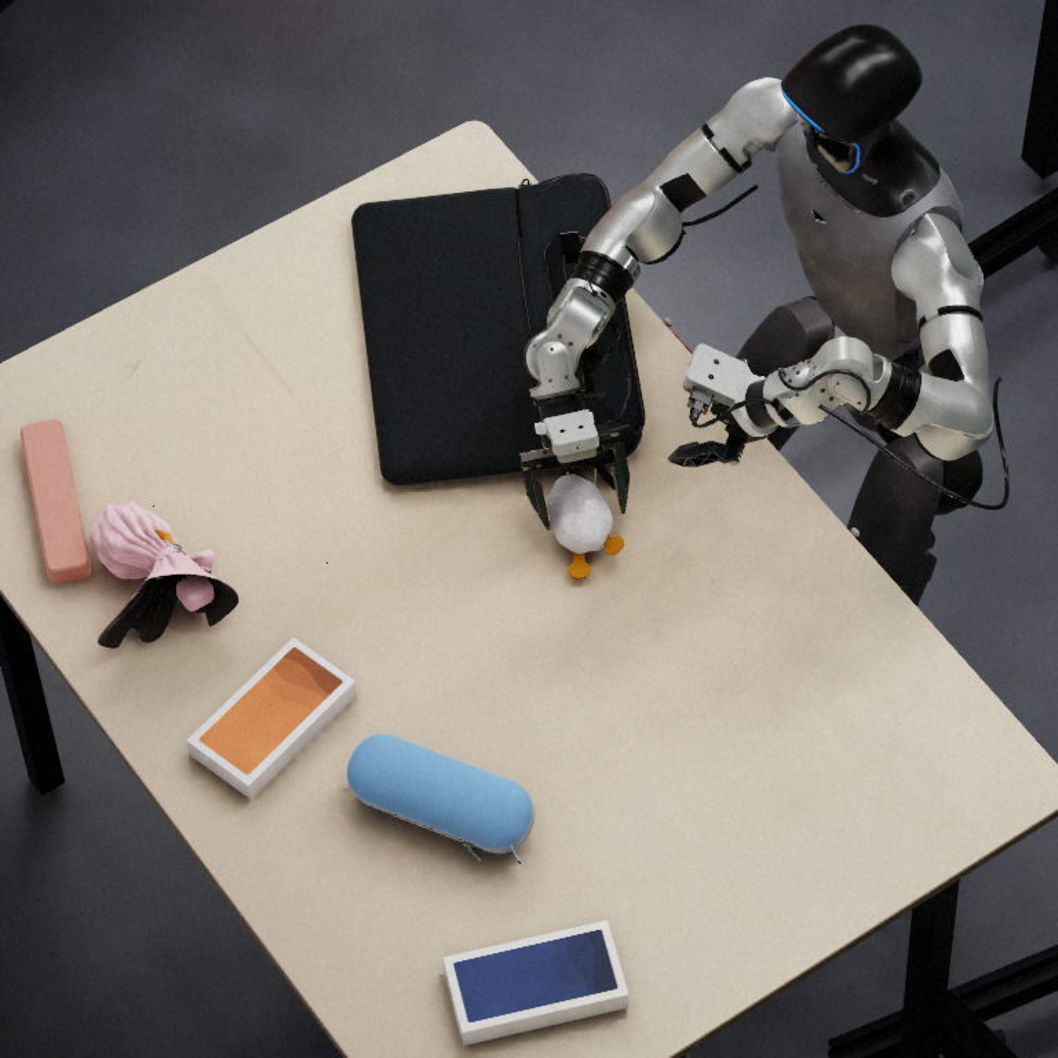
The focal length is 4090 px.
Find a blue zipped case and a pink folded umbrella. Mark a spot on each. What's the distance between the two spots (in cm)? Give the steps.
Blue zipped case: pixel (431, 805), depth ≈ 420.1 cm
Pink folded umbrella: pixel (142, 537), depth ≈ 436.5 cm
Gap in the image plane ≈ 42.1 cm
Depth gap = 436.5 - 420.1 = 16.4 cm
Straight-line distance = sqrt(gap in the image plane^2 + depth gap^2) = sqrt(42.1^2 + 16.4^2) = 45.2 cm
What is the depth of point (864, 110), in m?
4.181
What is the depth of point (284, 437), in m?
4.537
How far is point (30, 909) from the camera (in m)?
5.061
